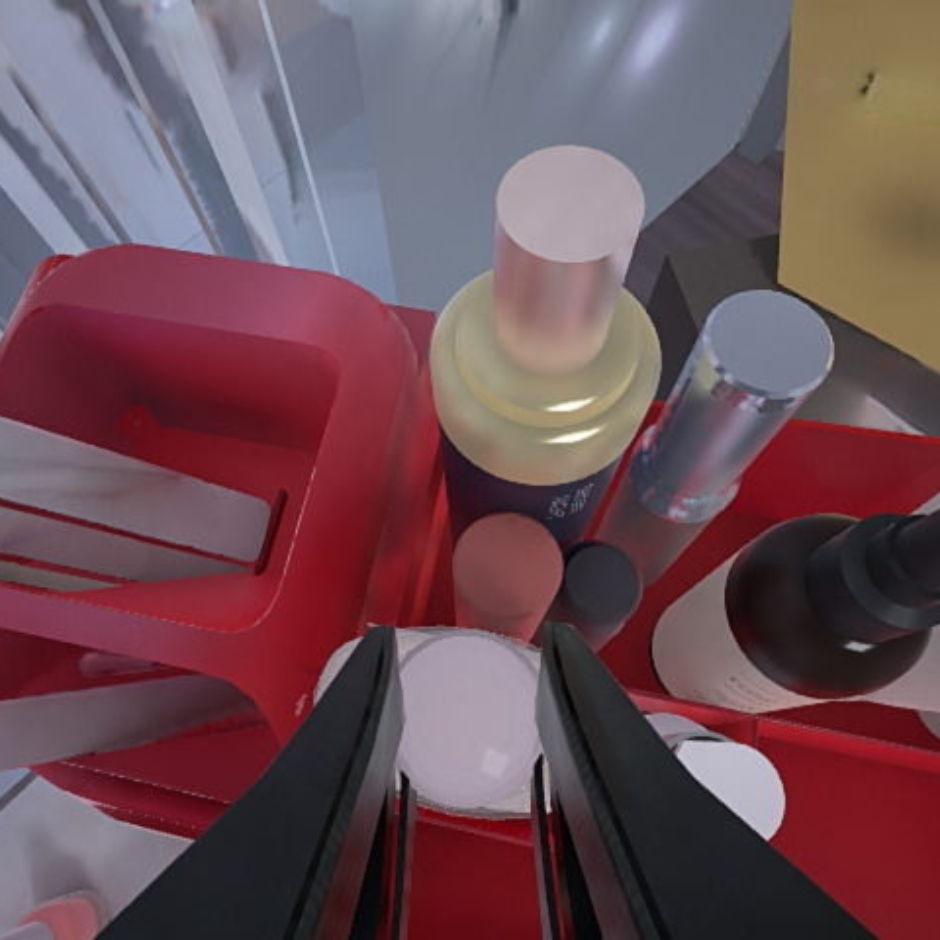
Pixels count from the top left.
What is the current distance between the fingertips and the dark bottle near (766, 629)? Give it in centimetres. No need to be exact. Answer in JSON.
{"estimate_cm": 10}
